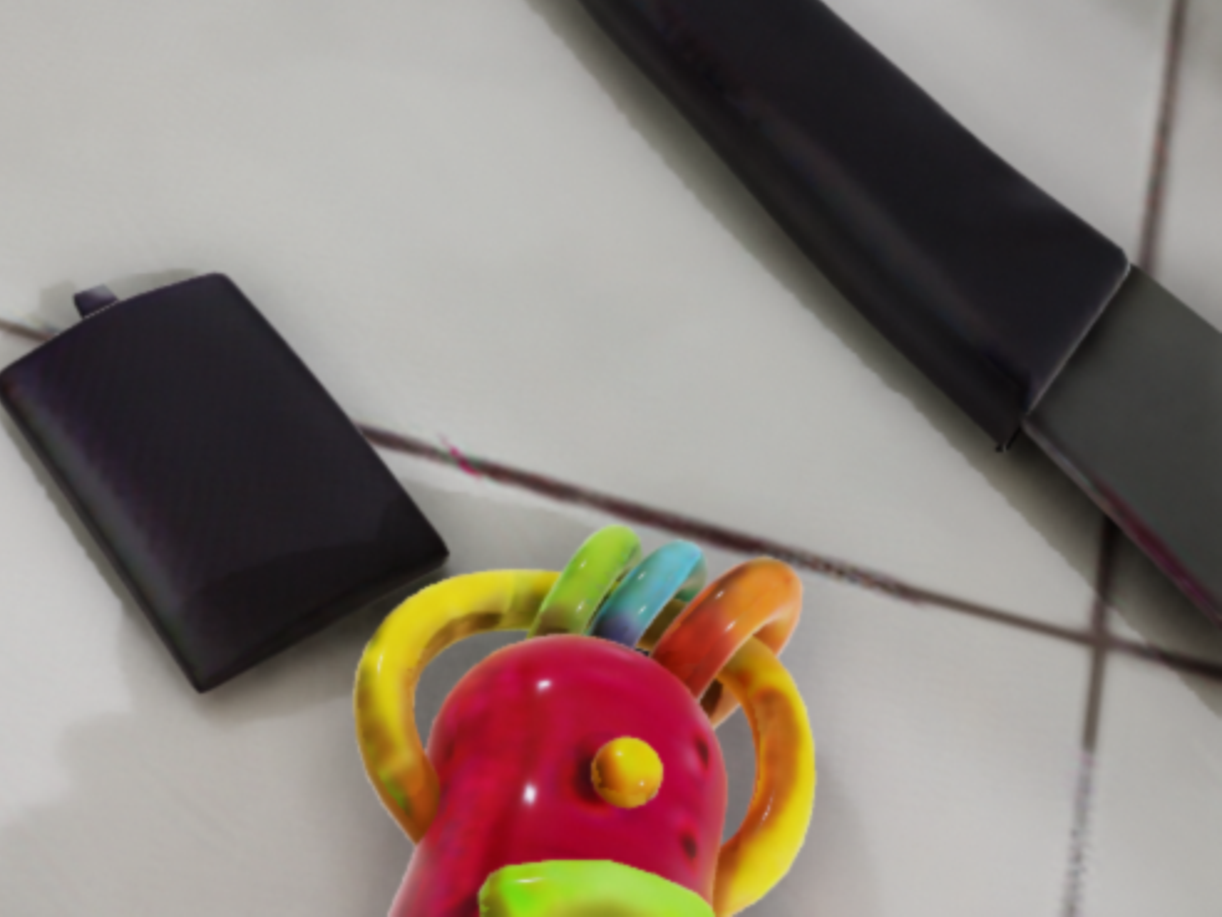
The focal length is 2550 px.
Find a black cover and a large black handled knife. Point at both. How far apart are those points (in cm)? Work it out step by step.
Black cover: at (276, 540), depth ~ 32.8 cm
Large black handled knife: at (962, 219), depth ~ 36.2 cm
Offset across the image ~ 10.4 cm
Depth offset = 36.2 - 32.8 = 3.4 cm
Total distance = sqrt(offset across the image**2 + depth offset**2) = sqrt(10.4**2 + 3.4**2) = 10.9 cm
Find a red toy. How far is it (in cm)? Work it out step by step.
Location: (624, 682)
Edges: (355, 720), (807, 720)
Apparent span = 807 - 355 = 452 px
Real span ~ 5.5 cm
Distance from the camera = focal length * real span / apparent span = 2550 * 5.5 / 452 = 31.0 cm
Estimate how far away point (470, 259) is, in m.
0.372
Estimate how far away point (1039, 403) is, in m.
0.351
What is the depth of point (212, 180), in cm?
37.7
